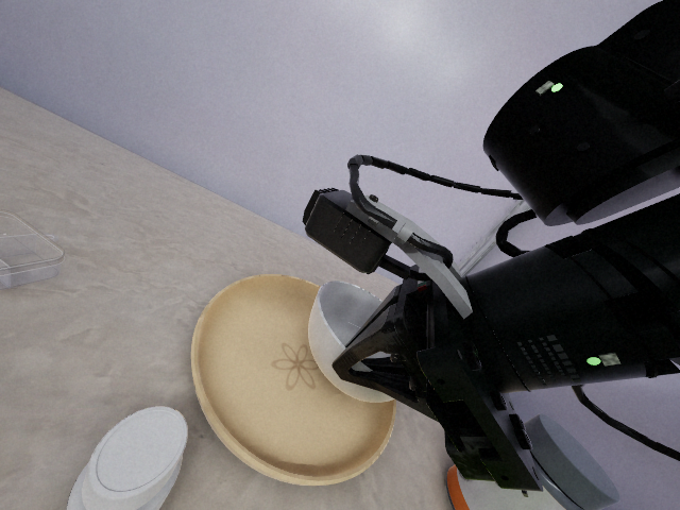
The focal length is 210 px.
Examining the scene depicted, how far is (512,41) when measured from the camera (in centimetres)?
41.6

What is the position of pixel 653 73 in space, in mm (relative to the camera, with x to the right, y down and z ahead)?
(121, -70, 81)

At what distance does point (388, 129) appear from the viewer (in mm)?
465

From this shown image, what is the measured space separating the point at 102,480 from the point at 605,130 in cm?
21.7

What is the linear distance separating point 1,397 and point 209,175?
462mm

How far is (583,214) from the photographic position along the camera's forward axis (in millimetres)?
93

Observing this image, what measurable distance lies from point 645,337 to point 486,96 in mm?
579

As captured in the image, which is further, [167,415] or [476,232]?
[476,232]

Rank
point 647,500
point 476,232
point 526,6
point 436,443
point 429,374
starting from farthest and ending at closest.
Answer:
point 476,232 → point 526,6 → point 647,500 → point 436,443 → point 429,374

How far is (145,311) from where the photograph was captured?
17.6 centimetres

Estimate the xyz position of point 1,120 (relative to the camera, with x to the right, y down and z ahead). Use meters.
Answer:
(-0.438, -0.174, 0.272)

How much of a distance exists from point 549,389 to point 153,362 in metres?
0.59

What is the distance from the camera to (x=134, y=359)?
14.7cm

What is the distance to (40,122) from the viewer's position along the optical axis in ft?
1.03

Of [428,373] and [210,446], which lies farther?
[210,446]

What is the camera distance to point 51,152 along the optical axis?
273 millimetres

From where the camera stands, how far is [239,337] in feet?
0.65

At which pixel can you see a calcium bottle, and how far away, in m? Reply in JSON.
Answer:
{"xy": [575, 472], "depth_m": 0.135}
